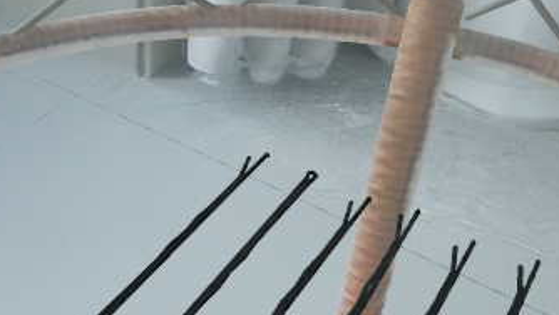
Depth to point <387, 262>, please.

Maybe 13.0cm.

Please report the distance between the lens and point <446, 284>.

Somewhere near 12.8cm.

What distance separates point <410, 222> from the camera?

Somewhere near 13.9cm.

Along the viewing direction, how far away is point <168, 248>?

It's 12.7cm away.

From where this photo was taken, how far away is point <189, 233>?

I'd say 13.0cm.

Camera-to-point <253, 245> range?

Approximately 13.0cm.

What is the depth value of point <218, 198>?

It's roughly 13.8cm from the lens.

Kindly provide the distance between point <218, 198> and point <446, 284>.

Somewhere around 4.1cm.

